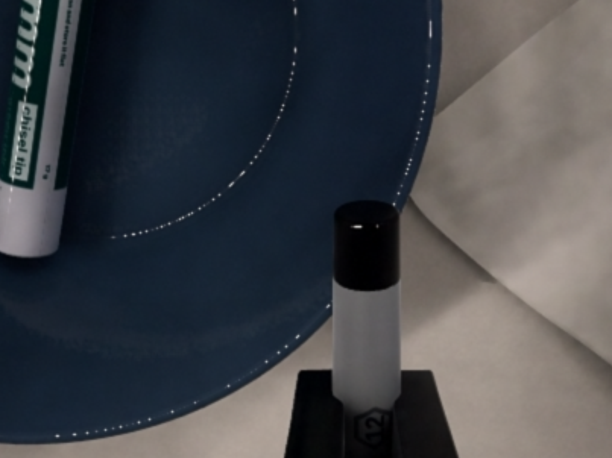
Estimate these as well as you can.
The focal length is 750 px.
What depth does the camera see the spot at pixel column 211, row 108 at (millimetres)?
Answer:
Roughly 211 mm from the viewpoint.
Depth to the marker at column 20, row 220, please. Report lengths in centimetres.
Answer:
20.1 cm or so.
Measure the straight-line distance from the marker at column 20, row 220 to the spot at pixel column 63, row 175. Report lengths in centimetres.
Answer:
I'd say 1.6 cm.
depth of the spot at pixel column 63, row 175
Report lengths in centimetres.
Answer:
The spot at pixel column 63, row 175 sits about 20.3 cm away.
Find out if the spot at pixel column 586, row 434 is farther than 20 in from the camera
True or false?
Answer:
False
